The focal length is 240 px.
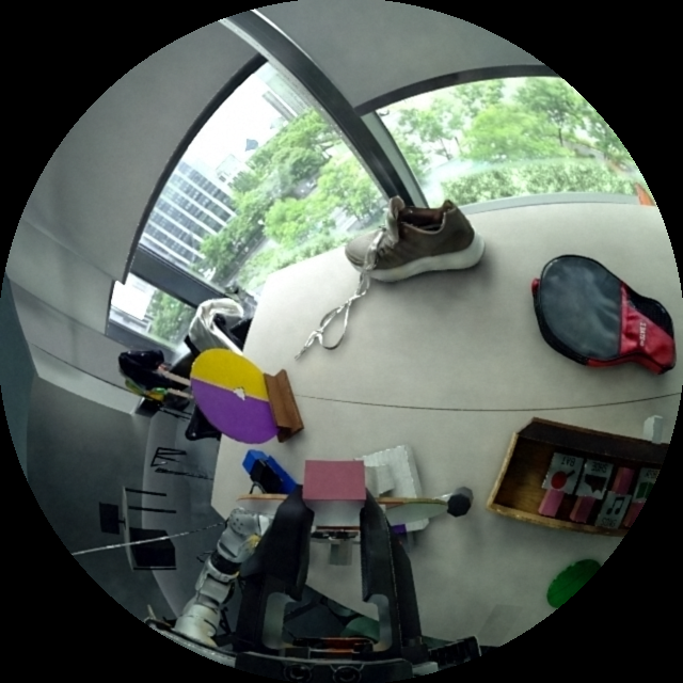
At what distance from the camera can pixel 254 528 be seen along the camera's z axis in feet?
0.94

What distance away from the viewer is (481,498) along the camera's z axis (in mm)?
224

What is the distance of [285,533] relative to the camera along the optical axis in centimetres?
5.9

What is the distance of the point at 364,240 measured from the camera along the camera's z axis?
1.462ft

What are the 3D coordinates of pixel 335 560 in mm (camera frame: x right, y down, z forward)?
(-5, 197, 148)

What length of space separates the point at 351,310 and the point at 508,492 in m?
0.42

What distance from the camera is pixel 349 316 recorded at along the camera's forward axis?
1.578 ft

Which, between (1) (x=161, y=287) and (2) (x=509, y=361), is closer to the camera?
(2) (x=509, y=361)

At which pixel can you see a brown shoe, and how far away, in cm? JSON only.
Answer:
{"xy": [417, 252], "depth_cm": 37.3}

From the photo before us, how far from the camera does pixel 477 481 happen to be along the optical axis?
23.9 cm

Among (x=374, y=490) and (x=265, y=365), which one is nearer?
(x=374, y=490)

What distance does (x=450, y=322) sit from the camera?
350 millimetres

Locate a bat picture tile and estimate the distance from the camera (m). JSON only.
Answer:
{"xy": [556, 483], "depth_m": 0.161}

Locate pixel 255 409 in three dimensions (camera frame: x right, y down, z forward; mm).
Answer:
(-160, 126, 409)

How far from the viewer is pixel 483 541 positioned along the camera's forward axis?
19.2cm

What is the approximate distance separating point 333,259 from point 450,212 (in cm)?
34.9

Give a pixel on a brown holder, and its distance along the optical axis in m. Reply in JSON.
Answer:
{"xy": [283, 397], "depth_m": 0.485}

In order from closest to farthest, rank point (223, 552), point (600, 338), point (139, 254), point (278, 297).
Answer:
point (600, 338) → point (223, 552) → point (278, 297) → point (139, 254)

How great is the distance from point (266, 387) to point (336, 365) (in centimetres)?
15.7

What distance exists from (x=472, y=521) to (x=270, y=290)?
757mm
